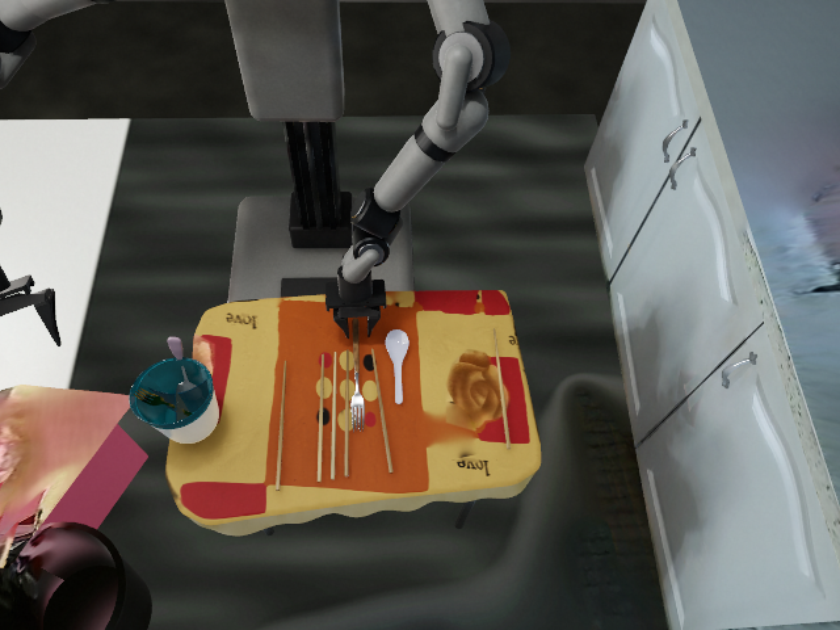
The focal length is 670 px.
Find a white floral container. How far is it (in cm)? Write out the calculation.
Pixel: (154, 378)
Opposite edges: (141, 372), (217, 421)
Span in pixels = √((217 - 141)² + (421 - 372)²) = 90 px
Real span ≈ 14.4 cm
Distance = focal length · real span / span in pixels = 670 · 14.4 / 90 = 107.2 cm
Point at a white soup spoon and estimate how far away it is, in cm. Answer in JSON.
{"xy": [402, 341], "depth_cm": 122.9}
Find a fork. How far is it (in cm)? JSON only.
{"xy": [356, 402], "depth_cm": 117.1}
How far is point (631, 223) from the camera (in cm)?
166.9
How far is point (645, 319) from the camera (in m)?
1.579
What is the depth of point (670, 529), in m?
1.431
